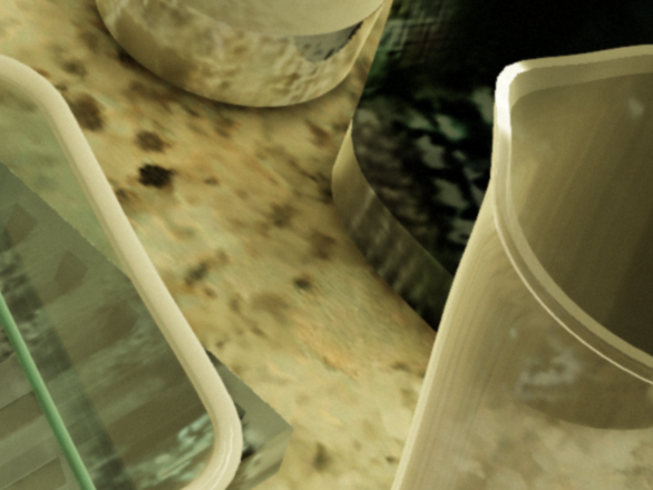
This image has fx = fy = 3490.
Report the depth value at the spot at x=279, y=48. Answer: The camera is 0.962 meters from the spot at x=279, y=48.
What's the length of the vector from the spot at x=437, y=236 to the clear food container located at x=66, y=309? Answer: Estimated: 0.121 meters.
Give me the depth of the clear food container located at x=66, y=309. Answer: The depth is 0.861 meters.
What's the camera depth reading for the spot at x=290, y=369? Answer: 0.916 meters.
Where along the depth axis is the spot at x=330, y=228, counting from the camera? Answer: The camera is 0.957 meters from the spot at x=330, y=228.
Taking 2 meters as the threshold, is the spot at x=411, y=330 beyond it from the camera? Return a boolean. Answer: false
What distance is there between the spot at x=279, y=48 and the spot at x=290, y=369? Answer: Estimated: 0.098 meters.
